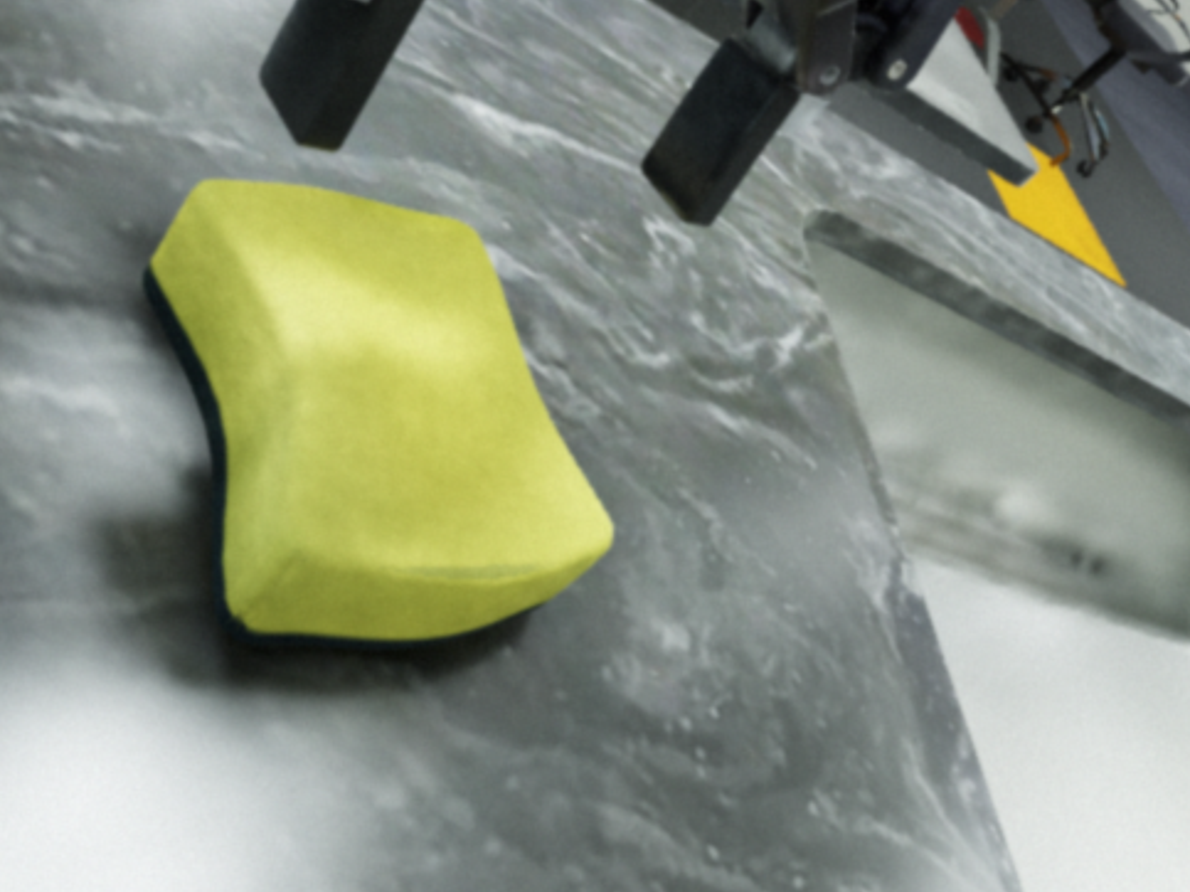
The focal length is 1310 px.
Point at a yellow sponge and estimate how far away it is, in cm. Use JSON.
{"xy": [365, 341], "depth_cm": 25.5}
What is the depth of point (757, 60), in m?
0.27
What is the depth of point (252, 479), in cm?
23.7
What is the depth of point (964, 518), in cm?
72.3
